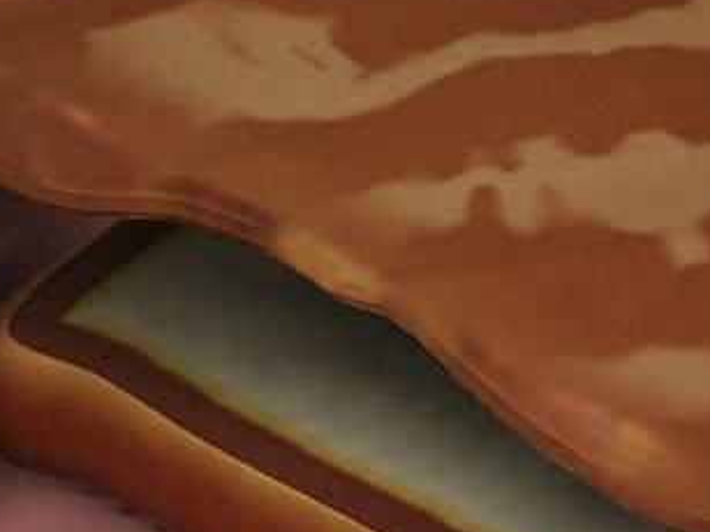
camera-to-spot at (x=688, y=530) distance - 16 inches
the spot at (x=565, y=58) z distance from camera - 18 inches
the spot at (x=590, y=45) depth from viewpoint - 18 inches
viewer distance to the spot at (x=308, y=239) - 17 inches
